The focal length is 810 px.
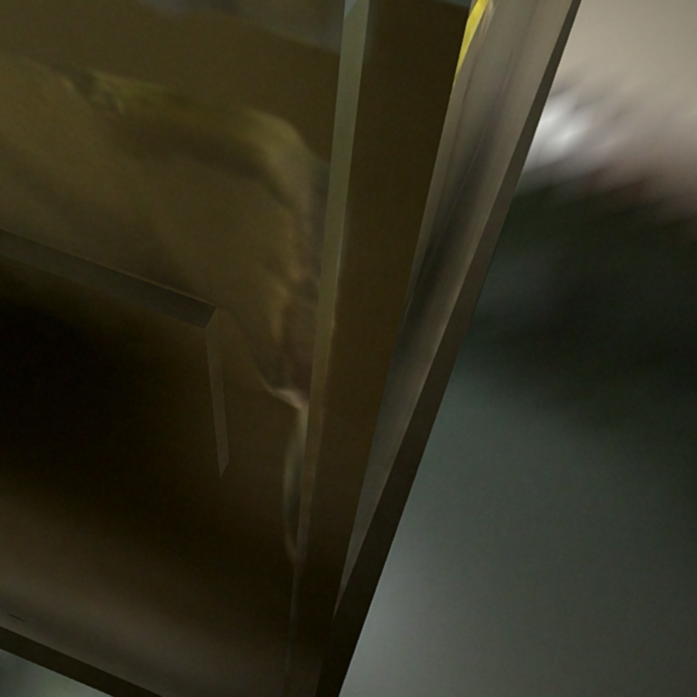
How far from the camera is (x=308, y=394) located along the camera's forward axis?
0.333 m

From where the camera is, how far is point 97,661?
105.8 centimetres

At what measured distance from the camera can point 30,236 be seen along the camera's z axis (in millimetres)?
316

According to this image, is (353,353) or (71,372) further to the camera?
(71,372)

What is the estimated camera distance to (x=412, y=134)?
0.211 meters

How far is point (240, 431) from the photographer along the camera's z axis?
38.2 centimetres

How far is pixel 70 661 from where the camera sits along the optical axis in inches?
43.60

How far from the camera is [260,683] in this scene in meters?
0.805

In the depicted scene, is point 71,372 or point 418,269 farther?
point 418,269

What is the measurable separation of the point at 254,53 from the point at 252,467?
24.4 cm

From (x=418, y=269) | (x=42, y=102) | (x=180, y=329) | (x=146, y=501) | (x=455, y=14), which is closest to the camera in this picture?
(x=455, y=14)

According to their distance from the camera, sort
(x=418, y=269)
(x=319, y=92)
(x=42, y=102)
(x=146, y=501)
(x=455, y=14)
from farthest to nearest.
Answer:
1. (x=418, y=269)
2. (x=146, y=501)
3. (x=42, y=102)
4. (x=319, y=92)
5. (x=455, y=14)

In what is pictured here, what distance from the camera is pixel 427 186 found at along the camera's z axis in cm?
22.3

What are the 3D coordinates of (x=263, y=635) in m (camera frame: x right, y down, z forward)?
(-0.069, 0.233, 0.657)

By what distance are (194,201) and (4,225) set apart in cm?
9.9

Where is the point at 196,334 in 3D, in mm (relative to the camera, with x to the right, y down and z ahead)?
(-62, -6, 328)

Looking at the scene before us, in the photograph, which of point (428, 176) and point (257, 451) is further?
point (257, 451)

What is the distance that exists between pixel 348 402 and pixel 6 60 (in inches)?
6.73

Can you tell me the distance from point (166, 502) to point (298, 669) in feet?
0.937

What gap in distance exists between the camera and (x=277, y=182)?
0.243m

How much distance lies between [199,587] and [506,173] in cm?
133.3

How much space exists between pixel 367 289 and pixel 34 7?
127 millimetres

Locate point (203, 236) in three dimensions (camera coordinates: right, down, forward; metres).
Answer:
(-0.049, -0.038, 0.276)
